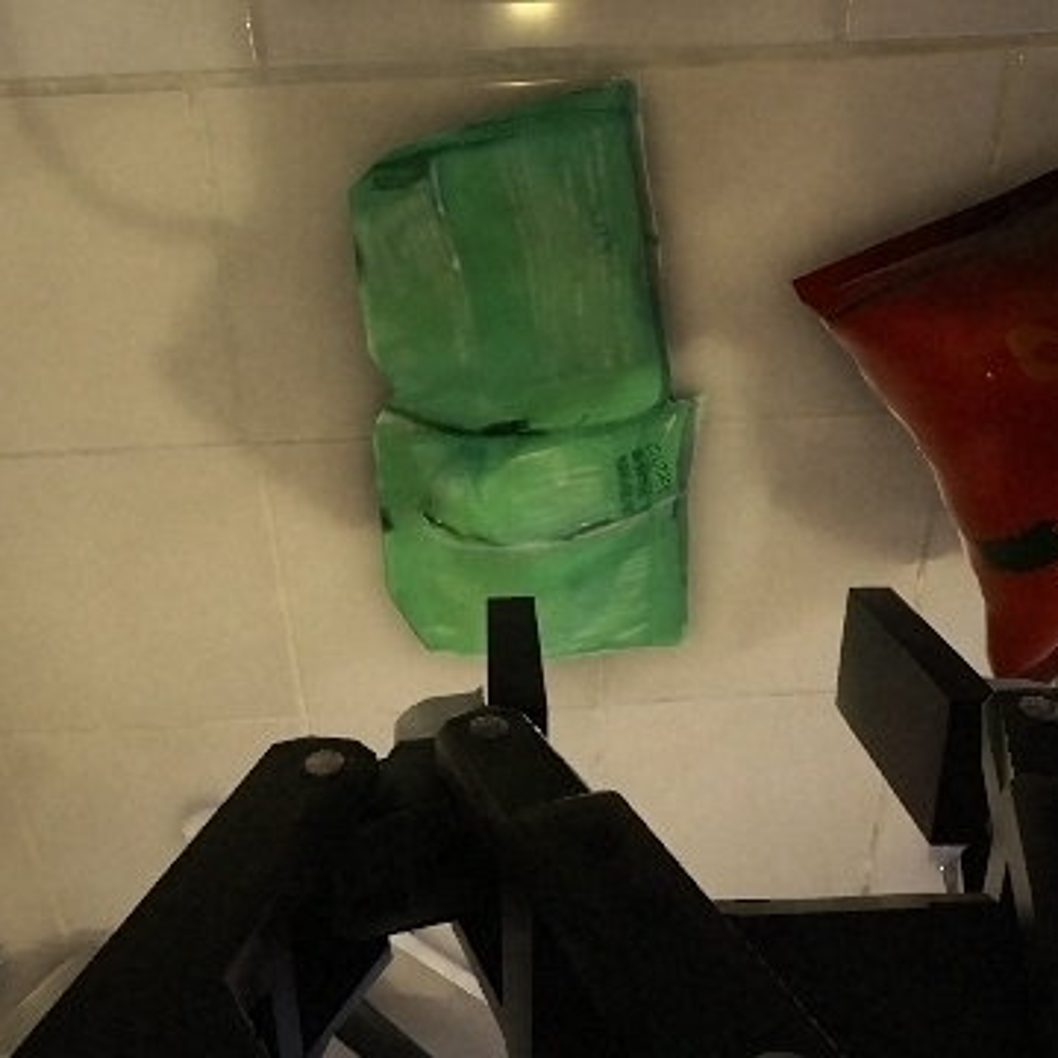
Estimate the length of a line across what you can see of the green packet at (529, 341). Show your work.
Actual size ≈ 17.3 cm
Edges: (507, 111), (561, 658)
Size in the image = √((561 - 507)² + (658 - 111)²) = 550 px
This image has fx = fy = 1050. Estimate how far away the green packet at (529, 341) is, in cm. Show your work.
Distance = focal length × actual size / size in the image = 1050 × 17.3 / 550 = 33.0 cm
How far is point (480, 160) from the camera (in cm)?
27.2
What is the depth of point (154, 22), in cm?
27.1
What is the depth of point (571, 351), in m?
0.302
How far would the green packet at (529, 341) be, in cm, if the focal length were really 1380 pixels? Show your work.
Distance = focal length × actual size / size in the image = 1380 × 17.3 / 550 = 43.4 cm
